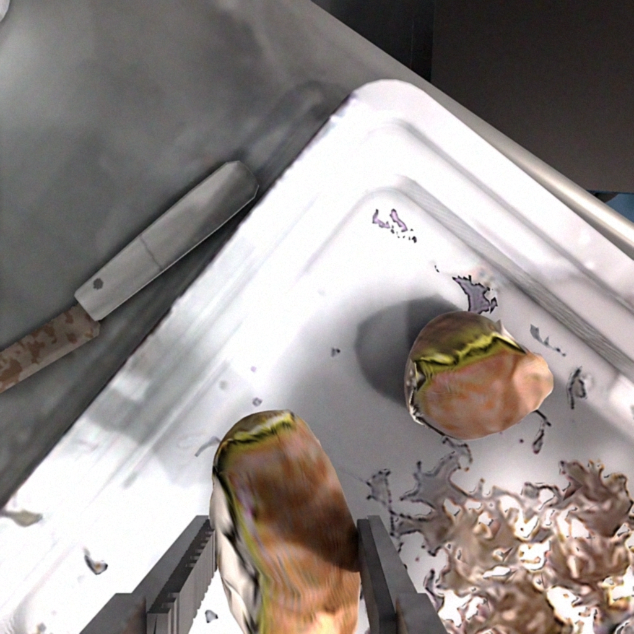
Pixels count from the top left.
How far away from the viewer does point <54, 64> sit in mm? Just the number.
245
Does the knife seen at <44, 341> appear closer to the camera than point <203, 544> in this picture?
no
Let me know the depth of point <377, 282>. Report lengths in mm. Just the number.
226
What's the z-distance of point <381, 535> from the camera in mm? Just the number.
134
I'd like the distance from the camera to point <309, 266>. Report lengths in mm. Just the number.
227
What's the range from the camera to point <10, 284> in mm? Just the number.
241
